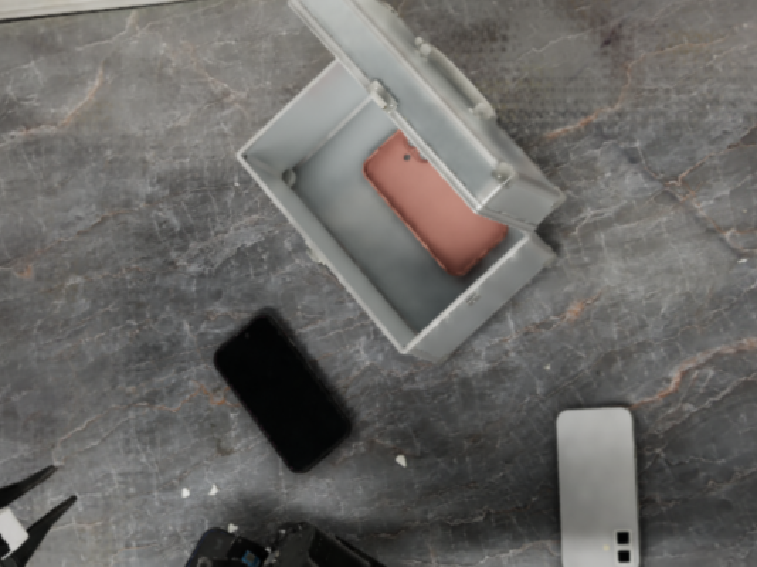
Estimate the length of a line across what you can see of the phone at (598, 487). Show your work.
Actual span ≈ 7.2 cm
Endpoints: (558, 489), (637, 486)
Apparent span = sqrt((637 - 558)^2 + (489 - 486)^2) = 79 px
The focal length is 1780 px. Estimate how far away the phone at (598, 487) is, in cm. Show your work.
Depth = focal length * actual span / apparent span = 1780 * 7.2 / 79 = 162.2 cm
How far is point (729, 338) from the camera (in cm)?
160.6
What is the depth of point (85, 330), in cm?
180.0
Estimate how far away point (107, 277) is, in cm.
180.5
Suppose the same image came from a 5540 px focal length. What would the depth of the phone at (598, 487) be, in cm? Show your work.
Depth = focal length * actual span / apparent span = 5540 * 7.2 / 79 = 504.9 cm
